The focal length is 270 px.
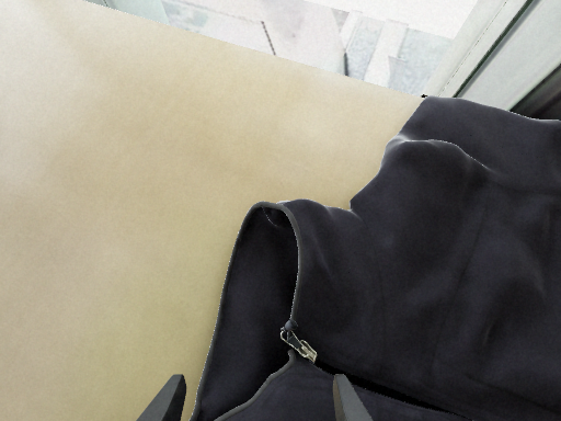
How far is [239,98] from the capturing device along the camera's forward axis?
0.305 m

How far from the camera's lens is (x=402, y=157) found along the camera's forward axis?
0.674 ft

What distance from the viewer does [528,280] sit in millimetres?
195

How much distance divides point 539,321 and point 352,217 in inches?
5.98

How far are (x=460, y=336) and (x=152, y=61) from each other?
0.411 meters

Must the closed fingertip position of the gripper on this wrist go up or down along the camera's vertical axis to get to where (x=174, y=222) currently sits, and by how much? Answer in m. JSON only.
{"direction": "up", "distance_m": 0.058}

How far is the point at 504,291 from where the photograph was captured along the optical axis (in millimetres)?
187

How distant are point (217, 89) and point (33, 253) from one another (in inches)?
9.52

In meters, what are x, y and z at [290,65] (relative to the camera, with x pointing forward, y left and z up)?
(0.323, -0.013, 0.175)

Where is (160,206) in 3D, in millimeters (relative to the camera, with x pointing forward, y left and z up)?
(255, 114, 4)

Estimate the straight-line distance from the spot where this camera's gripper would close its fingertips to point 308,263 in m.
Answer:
0.078

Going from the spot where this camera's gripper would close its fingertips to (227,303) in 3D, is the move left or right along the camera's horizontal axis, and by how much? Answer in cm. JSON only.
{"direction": "left", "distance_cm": 3.4}

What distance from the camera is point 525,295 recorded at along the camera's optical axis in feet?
0.632

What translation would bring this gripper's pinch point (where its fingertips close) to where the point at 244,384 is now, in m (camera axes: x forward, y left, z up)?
(0.078, 0.016, -0.052)

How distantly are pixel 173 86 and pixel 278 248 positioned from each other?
9.17 inches

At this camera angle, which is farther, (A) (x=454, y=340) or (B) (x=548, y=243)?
(B) (x=548, y=243)

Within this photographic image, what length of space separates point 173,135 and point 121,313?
0.583 ft

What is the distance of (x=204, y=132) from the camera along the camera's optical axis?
28.7 centimetres

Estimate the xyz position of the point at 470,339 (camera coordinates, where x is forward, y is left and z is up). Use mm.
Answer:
(181, -128, -87)

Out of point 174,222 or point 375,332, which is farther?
point 174,222

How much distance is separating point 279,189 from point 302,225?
0.093m

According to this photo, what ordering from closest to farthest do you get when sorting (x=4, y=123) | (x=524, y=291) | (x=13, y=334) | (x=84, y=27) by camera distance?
(x=524, y=291) < (x=13, y=334) < (x=4, y=123) < (x=84, y=27)

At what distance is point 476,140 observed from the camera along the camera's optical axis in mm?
249

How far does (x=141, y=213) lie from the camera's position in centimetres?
25.3

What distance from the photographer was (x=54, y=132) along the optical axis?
28.8 cm

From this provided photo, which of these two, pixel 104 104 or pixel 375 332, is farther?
pixel 104 104

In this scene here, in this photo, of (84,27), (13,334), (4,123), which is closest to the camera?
(13,334)
